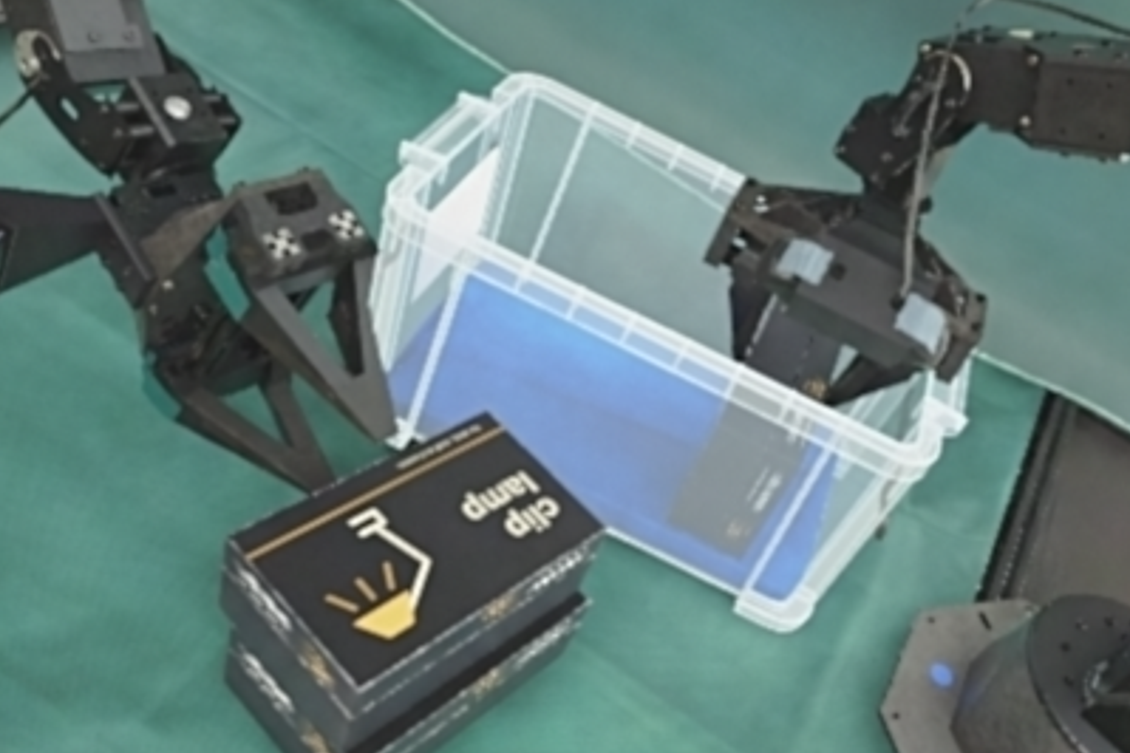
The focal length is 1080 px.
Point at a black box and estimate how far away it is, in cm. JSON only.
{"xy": [375, 595], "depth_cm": 44.6}
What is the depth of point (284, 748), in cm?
48.5
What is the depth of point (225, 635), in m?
0.520
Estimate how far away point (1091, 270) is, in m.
0.890
